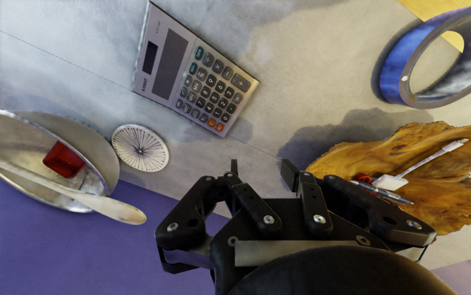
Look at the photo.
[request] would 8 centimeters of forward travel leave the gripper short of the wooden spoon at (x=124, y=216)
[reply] nope
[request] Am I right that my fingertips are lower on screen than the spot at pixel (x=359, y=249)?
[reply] nope
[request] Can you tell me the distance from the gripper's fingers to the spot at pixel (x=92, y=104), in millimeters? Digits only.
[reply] 287
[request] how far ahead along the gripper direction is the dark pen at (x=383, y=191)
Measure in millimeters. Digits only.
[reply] 35
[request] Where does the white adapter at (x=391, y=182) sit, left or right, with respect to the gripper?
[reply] right
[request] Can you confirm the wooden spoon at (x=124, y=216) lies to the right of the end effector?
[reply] nope
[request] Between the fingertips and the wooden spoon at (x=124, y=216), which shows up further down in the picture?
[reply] the wooden spoon at (x=124, y=216)
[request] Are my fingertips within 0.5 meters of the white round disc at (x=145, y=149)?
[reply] yep
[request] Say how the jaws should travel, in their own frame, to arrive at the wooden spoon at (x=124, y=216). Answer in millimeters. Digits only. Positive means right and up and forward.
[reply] [-225, -117, 41]
